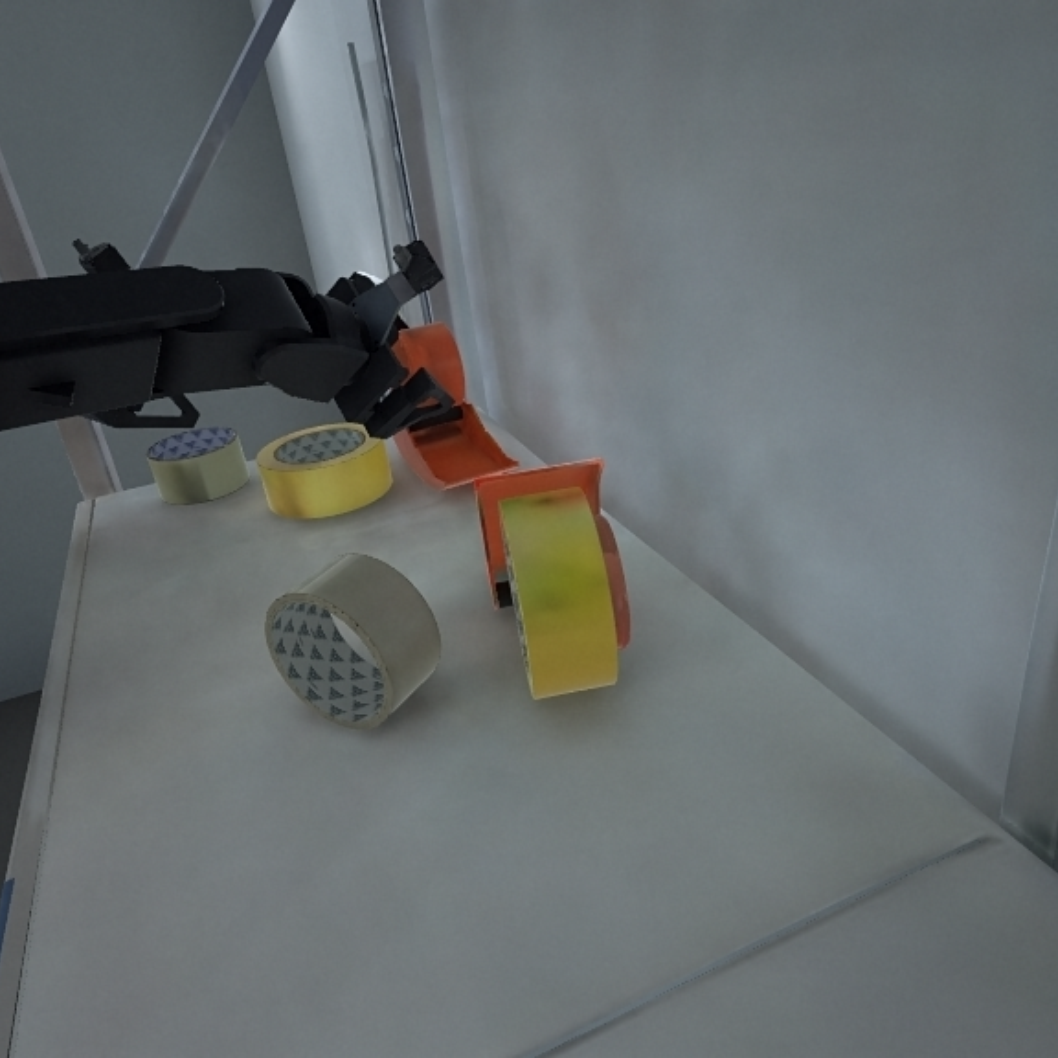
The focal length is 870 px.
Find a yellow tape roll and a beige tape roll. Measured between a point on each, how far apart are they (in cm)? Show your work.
Yellow tape roll: at (540, 551), depth ≈ 43.4 cm
Beige tape roll: at (292, 638), depth ≈ 49.7 cm
Offset across the image ≈ 15.1 cm
Depth offset = 49.7 - 43.4 = 6.3 cm
Straight-line distance = sqrt(offset across the image^2 + depth offset^2) = sqrt(15.1^2 + 6.3^2) = 16.4 cm
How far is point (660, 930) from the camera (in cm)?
35.0
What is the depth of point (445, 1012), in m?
0.329
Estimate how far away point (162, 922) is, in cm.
38.1
